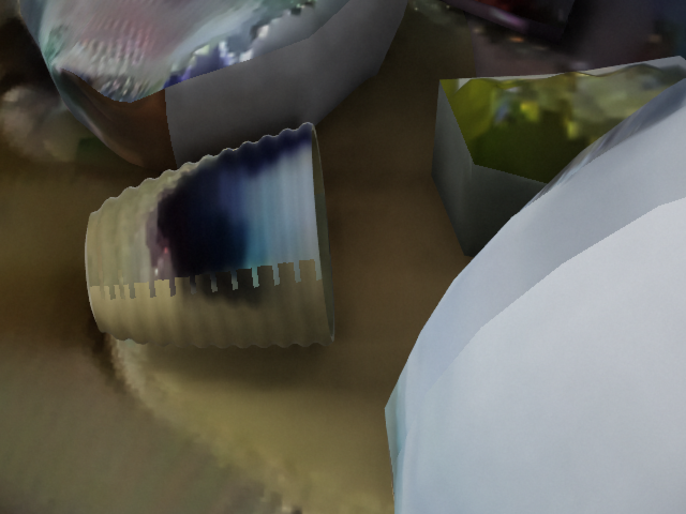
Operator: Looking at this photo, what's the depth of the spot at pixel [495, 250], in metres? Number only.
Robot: 0.803
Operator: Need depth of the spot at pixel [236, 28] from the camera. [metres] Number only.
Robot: 0.967
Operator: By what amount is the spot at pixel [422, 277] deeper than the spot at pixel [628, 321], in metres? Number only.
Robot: 0.310
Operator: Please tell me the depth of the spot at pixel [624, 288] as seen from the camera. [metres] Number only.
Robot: 0.700
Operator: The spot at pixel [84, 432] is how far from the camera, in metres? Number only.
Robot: 0.965
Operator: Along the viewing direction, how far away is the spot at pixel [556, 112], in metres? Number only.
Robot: 0.964
